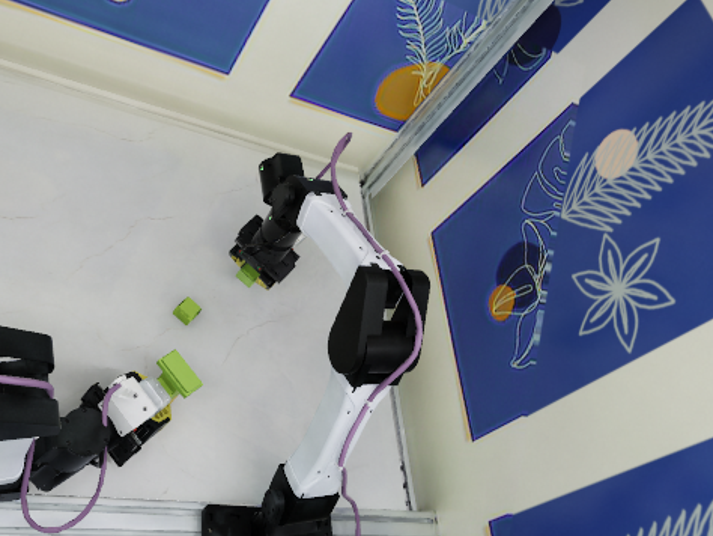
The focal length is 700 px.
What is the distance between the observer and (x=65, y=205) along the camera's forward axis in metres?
1.12

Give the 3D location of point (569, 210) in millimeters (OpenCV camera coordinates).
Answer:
(319, -87, 1056)

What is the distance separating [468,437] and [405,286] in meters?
0.46

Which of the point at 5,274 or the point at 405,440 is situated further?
the point at 405,440

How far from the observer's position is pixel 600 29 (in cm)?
107.2

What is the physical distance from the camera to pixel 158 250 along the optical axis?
3.828 ft

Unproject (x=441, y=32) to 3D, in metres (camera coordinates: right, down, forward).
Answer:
(0.154, -0.428, 1.271)

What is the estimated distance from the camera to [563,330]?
3.347 feet

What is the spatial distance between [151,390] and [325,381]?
406 millimetres

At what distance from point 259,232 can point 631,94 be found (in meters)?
0.57

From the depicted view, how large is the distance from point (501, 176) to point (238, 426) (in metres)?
0.60

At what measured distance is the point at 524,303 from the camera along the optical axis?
110.0cm

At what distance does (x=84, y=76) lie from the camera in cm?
125.8

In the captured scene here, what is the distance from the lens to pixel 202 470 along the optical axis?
1.01 m

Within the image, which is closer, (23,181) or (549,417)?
(549,417)

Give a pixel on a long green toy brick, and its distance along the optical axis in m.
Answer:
(169, 362), 0.949 m

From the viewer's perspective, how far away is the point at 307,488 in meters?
0.88

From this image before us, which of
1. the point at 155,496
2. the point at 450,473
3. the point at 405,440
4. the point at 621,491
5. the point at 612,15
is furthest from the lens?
the point at 405,440
